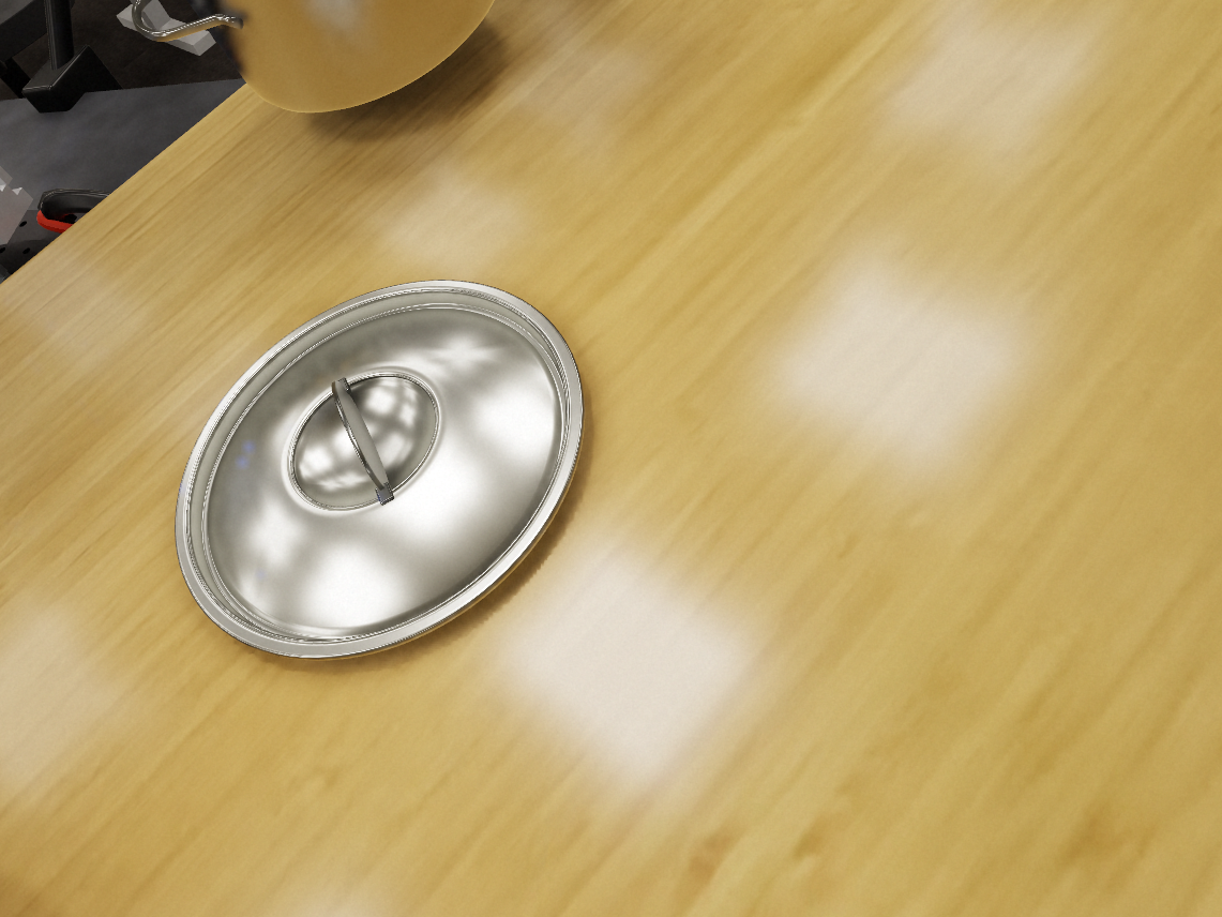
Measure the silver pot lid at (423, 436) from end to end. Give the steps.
True size ~ 12.0 cm
Opposite edges: (198, 606), (560, 334)
Size in pixels = sqrt((560 - 198)**2 + (606 - 334)**2) = 453 px
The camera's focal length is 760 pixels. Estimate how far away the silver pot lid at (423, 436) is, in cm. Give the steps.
Depth = focal length * true size / size in pixels = 760 * 12.0 / 453 = 20.1 cm
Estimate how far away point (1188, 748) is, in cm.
12.9
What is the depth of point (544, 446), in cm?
19.6
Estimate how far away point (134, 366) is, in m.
0.270
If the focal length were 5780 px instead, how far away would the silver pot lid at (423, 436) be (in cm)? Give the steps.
Depth = focal length * true size / size in pixels = 5780 * 12.0 / 453 = 153.1 cm
